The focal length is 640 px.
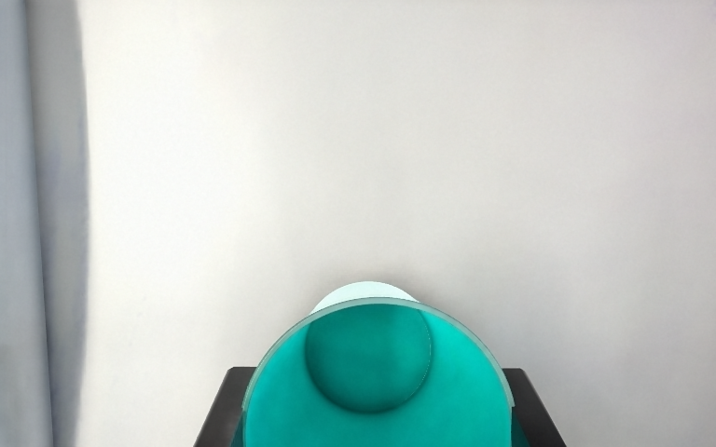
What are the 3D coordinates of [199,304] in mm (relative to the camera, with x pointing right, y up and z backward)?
(-49, -25, -197)

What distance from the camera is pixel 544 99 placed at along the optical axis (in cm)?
19.1

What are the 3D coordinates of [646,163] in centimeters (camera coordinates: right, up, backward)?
(8.6, 1.8, -19.1)

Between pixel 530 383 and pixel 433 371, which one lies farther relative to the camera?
pixel 433 371

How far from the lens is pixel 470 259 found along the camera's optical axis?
19.4cm

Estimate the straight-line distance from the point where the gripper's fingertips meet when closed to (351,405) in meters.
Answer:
0.046

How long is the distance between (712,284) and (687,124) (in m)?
0.049

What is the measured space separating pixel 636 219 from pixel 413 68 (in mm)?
81

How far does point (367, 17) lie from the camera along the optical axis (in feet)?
0.629

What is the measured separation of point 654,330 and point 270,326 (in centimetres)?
11.7

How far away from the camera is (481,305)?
0.637 ft

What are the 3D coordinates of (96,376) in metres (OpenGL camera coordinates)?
(-0.082, -0.048, -0.200)

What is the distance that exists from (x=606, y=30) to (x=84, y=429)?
0.662 ft

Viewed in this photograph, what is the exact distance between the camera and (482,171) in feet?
0.632

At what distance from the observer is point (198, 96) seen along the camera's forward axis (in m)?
0.195

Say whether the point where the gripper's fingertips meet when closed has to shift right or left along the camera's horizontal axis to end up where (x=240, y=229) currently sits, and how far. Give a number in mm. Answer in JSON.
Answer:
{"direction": "left", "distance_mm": 40}

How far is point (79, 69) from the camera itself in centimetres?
19.6

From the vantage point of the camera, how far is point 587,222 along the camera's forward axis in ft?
0.630

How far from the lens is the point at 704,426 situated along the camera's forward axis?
0.193 metres

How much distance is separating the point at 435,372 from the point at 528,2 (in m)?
0.112

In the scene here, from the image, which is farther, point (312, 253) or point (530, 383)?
point (312, 253)

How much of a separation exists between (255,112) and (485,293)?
8.9 cm

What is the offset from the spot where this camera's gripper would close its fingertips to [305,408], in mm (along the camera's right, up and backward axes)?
(-17, -8, -25)

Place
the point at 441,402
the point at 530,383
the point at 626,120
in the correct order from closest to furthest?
1. the point at 530,383
2. the point at 441,402
3. the point at 626,120

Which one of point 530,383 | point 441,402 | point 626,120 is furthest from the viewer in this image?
point 626,120

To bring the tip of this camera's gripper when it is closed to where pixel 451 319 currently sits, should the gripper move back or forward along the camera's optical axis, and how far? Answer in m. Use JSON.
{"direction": "back", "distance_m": 0.022}

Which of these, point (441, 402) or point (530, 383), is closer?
point (530, 383)
